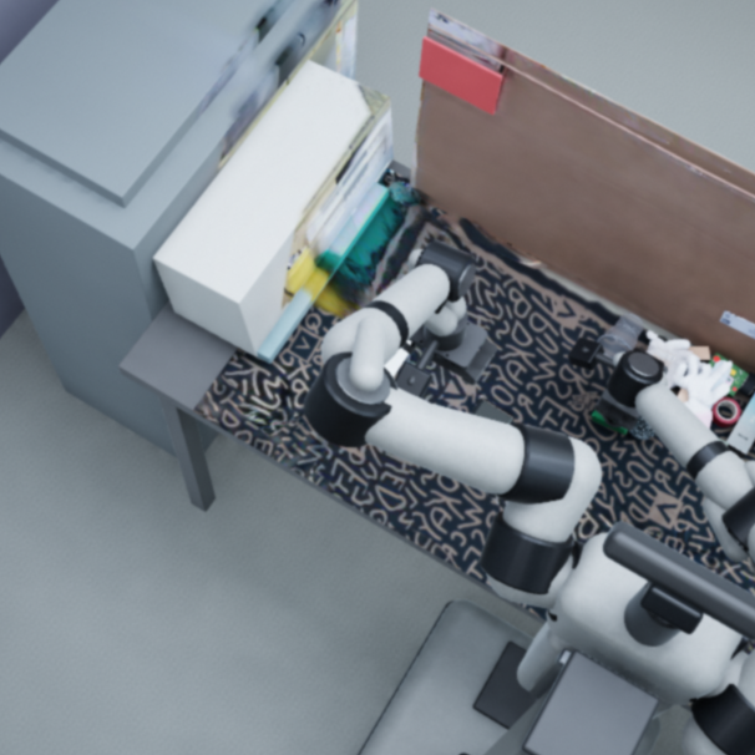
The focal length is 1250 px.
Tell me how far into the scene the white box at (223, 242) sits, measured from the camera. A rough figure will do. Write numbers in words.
One hundred ninety-four centimetres.

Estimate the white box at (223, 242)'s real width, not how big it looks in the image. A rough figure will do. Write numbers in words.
Twenty-six centimetres.

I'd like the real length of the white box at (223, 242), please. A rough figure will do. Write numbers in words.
Forty-eight centimetres.

